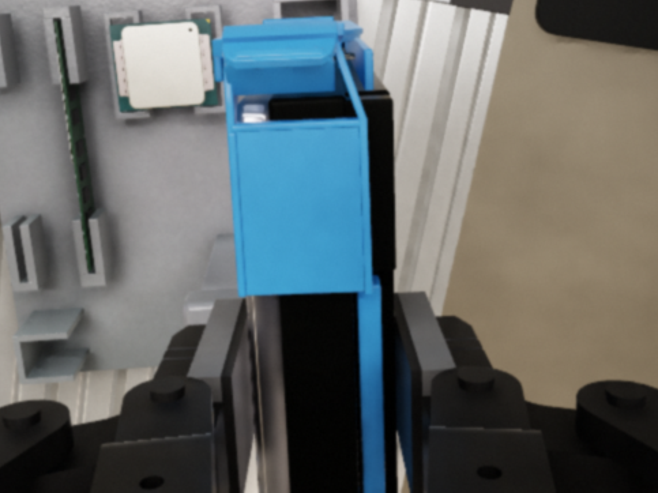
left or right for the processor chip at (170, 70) Left
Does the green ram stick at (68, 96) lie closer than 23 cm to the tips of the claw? Nope
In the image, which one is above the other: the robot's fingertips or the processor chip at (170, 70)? The processor chip at (170, 70)
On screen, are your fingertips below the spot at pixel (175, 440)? Nope
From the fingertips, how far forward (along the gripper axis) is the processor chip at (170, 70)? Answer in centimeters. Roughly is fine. Approx. 30 cm
